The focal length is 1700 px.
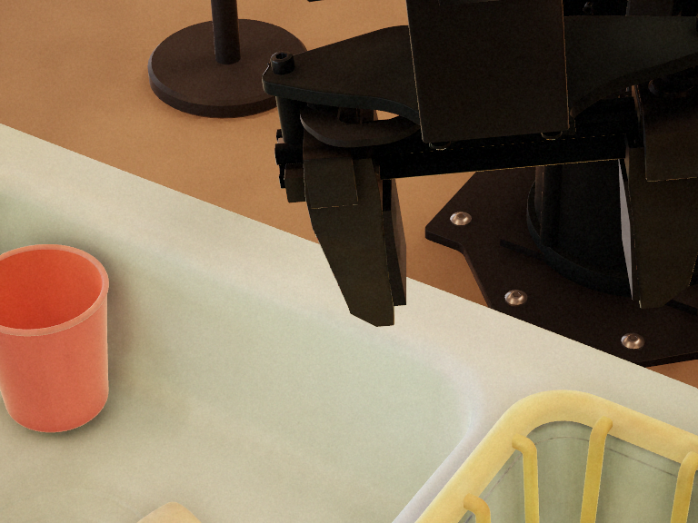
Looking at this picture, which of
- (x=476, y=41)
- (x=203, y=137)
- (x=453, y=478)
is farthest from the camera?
(x=203, y=137)

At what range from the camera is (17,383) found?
0.525 metres

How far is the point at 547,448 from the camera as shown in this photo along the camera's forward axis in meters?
0.461

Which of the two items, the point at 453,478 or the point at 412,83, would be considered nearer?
the point at 412,83

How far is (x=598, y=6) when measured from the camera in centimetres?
62.6

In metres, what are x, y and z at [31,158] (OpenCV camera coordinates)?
(-0.104, -0.034, 0.560)

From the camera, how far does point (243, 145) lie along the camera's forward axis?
0.762 meters

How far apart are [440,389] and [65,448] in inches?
5.07

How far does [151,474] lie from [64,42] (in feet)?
1.187

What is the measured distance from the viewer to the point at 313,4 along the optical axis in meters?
0.859

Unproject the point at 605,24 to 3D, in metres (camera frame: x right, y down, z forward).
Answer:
(0.055, -0.051, 0.366)

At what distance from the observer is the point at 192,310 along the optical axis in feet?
1.730

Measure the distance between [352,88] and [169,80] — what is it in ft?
1.444

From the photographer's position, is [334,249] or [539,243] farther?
[539,243]

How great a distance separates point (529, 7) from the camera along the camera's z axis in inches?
12.34

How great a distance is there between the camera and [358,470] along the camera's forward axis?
518mm

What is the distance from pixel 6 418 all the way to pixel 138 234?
0.251ft
